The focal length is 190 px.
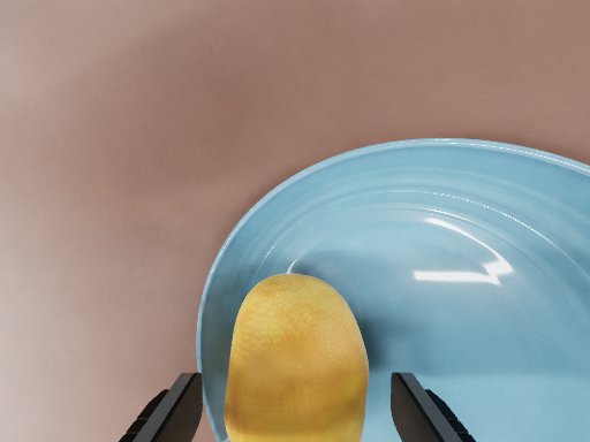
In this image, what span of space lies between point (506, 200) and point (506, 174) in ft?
0.046

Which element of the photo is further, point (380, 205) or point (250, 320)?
point (380, 205)

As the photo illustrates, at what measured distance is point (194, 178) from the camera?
13.6 cm

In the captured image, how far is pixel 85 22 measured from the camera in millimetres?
161

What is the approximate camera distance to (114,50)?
6.01 inches

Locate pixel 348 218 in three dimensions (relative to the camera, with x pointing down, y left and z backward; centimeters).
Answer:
(-0.2, -2.8, -10.3)

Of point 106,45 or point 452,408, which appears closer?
point 452,408

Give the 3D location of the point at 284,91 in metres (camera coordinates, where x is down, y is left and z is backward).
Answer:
(-0.077, 0.007, -0.116)

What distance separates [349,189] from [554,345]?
0.355ft

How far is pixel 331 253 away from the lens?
0.106m

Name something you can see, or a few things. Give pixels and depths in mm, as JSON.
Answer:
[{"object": "yellow potato", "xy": [318, 352], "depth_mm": 66}]

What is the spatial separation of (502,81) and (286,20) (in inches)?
4.56

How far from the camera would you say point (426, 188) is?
8.9 cm

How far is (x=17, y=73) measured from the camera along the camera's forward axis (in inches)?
7.44

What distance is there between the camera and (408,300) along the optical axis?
9.5 centimetres

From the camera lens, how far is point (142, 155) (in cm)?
14.9

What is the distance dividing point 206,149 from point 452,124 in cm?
14.1

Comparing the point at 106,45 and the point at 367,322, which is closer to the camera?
the point at 367,322
